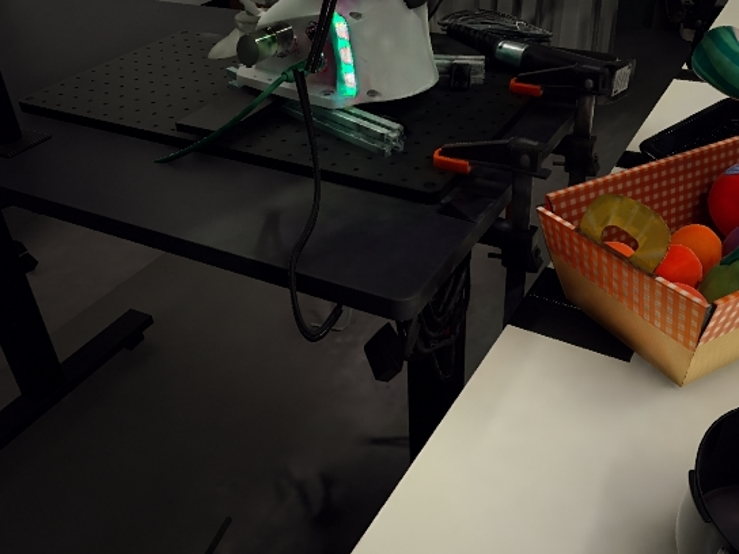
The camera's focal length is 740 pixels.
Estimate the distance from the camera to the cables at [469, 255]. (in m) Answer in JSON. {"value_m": 0.685}
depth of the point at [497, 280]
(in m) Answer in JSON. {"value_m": 2.027}
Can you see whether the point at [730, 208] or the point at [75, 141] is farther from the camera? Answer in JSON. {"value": "point at [75, 141]"}
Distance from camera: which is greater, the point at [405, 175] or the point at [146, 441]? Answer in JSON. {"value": "point at [146, 441]"}
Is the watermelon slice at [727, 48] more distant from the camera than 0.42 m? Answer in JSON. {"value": true}
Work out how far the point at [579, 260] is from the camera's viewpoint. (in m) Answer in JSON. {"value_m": 0.604}
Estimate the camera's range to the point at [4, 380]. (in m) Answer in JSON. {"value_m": 1.780}
